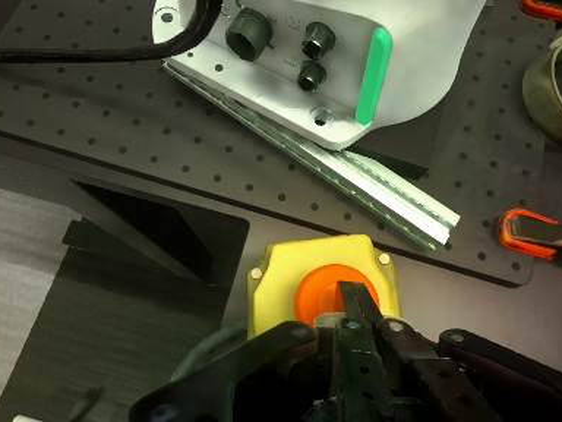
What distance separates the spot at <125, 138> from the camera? 29.4 cm
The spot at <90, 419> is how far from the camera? 99.4 cm
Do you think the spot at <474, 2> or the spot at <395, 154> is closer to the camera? the spot at <474, 2>
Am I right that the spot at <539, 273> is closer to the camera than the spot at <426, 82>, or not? nope
